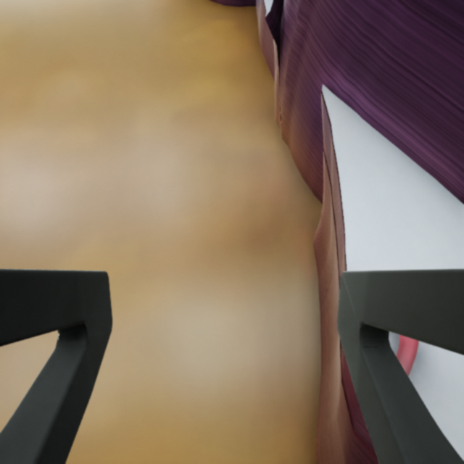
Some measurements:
You're trying to reach point <410, 14>. Move left or right?
a: right b: left
a
how should the end effector move to reach point <157, 3>, relative to itself
a: left by 7.8 cm; down by 16.8 cm; forward by 37.7 cm b: left by 7.8 cm; up by 16.8 cm; forward by 37.7 cm c: right by 7.8 cm; down by 16.8 cm; forward by 37.7 cm d: right by 7.8 cm; up by 16.8 cm; forward by 37.7 cm
b
Tell me if the tool tip is pointed at point <402, 268> with no more than 4 cm of miss.
a: No b: Yes
a
Is point <410, 14> still farther away than 10 cm along the line the tool tip is pointing?
a: Yes b: No
b
